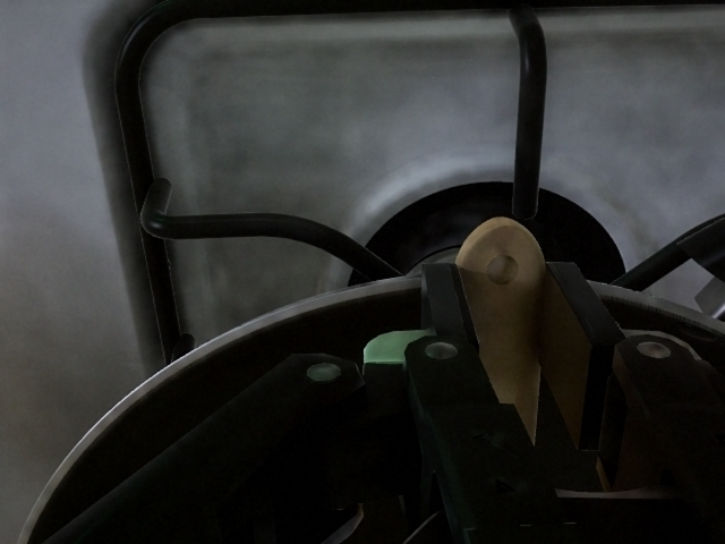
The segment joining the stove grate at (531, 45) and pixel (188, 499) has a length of 150 millimeters.
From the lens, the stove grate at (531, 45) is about 203 millimeters away.
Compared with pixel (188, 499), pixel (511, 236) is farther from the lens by 67 millimeters.
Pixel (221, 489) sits 96 millimeters from the camera.
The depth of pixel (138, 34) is 227 millimeters.
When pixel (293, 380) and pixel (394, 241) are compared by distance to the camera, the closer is pixel (293, 380).
